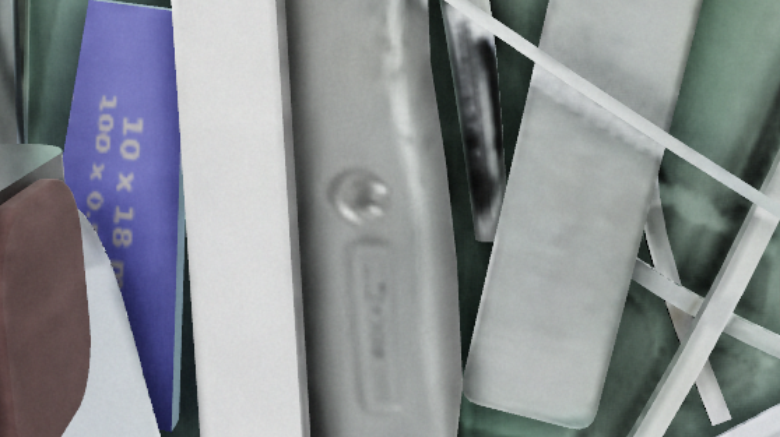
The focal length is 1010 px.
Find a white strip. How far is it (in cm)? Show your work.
Pixel: (228, 314)
Edges: (181, 163), (293, 155)
Span in pixels = sqrt((293 - 181)^2 + (163 - 155)^2) = 112 px
True span: about 2.5 cm
Distance = focal length * true span / span in pixels = 1010 * 2.5 / 112 = 22.5 cm
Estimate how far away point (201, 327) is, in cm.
22.2
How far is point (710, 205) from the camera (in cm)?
23.8
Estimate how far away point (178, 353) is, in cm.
23.8
